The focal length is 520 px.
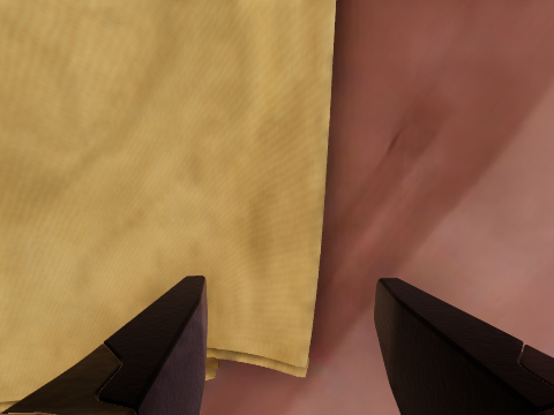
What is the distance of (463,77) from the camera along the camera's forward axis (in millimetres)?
115

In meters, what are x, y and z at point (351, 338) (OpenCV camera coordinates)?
(0.020, 0.035, 0.140)

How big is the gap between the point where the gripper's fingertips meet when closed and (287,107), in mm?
40

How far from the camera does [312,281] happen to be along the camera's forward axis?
0.125 metres

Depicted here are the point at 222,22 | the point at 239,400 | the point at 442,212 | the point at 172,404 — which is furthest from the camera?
the point at 239,400

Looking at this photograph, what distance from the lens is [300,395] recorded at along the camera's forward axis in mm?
148

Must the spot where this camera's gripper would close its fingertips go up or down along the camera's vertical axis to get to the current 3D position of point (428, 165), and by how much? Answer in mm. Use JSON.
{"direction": "up", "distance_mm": 29}

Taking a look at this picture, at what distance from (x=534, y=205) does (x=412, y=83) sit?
42 millimetres

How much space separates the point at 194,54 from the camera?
0.102 metres

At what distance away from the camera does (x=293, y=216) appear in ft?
0.387

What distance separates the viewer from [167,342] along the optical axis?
74mm

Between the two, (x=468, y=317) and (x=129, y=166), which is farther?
(x=129, y=166)

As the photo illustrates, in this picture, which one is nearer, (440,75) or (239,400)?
(440,75)

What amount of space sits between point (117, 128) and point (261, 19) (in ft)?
0.123

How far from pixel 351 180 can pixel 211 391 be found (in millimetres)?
72

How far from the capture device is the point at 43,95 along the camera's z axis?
0.346 feet

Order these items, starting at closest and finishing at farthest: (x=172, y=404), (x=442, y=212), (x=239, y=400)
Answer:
(x=172, y=404), (x=442, y=212), (x=239, y=400)

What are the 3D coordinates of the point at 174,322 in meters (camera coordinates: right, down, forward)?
(-0.016, 0.018, 0.082)

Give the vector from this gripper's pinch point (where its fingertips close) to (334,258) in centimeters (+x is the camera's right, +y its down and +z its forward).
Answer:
(1.1, -0.7, 2.1)

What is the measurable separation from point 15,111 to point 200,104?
3.9 cm

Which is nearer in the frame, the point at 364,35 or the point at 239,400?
the point at 364,35

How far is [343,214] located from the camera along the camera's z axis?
4.98 inches

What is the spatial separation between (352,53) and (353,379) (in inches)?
3.42

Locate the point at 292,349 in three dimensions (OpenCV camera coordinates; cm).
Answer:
(0.4, 3.6, 13.3)

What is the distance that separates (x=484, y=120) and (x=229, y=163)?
5.7 cm

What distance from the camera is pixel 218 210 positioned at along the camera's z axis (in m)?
0.120

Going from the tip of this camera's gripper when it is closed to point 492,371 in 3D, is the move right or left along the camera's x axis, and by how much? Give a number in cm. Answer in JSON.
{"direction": "right", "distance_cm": 2.4}
